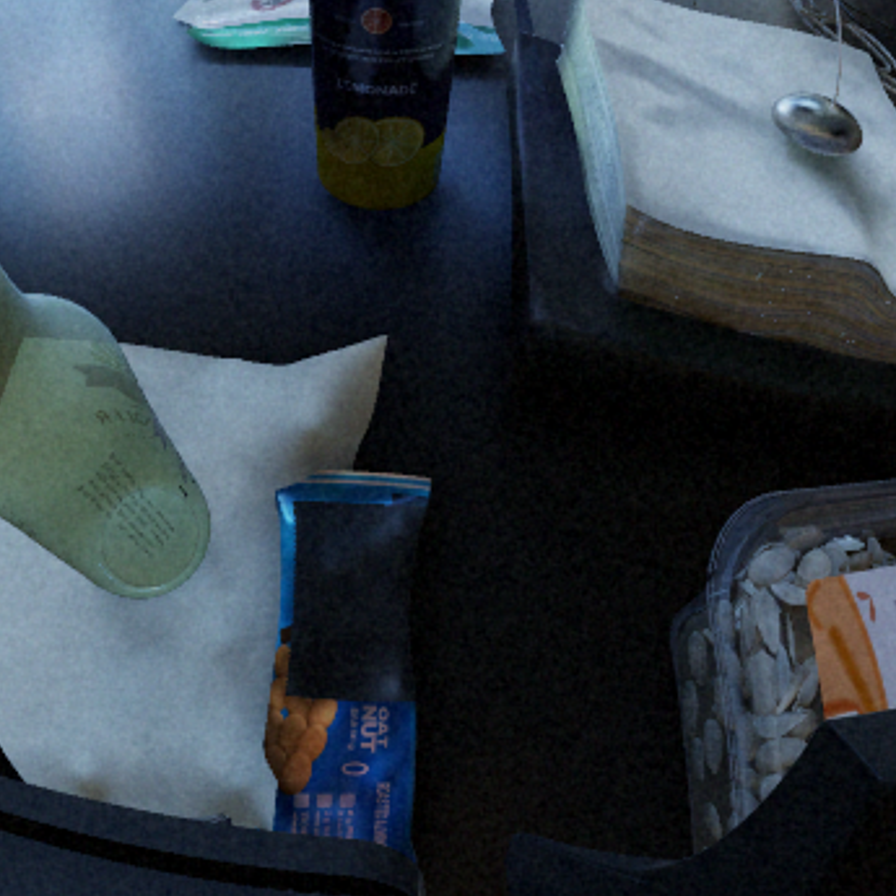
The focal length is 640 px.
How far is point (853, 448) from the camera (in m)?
0.227
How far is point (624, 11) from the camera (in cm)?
22.7
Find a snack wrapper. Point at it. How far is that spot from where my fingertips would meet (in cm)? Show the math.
Where the fingertips would meet: pixel (370, 842), depth ≈ 13.6 cm
Snack wrapper: pixel (357, 759), depth ≈ 17.0 cm
Forward = object depth - fingertip depth = 17.0 - 13.6 = 3.4 cm
Right of the fingertips ≈ -0.4 cm
Down from the fingertips ≈ -0.7 cm
Straight-line distance = √(forward² + right² + down²) = √(3.4² + (-0.4)² + (-0.7)²) = 3.5 cm
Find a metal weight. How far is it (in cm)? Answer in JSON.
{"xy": [790, 115], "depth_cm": 17.8}
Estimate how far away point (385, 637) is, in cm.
18.5
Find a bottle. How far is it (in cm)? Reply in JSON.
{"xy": [71, 416], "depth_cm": 11.0}
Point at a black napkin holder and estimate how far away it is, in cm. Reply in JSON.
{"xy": [606, 349], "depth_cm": 20.1}
